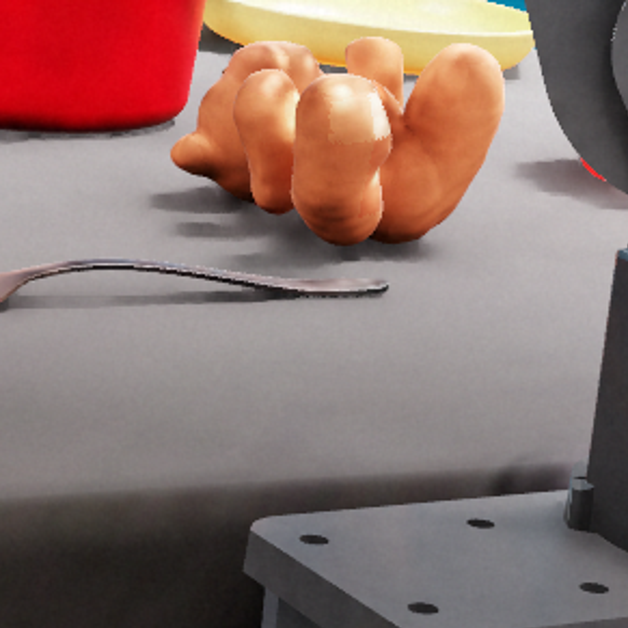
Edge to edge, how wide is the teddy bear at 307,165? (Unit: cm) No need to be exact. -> Roughly 10cm.
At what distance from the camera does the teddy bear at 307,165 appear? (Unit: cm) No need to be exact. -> 80cm from the camera.
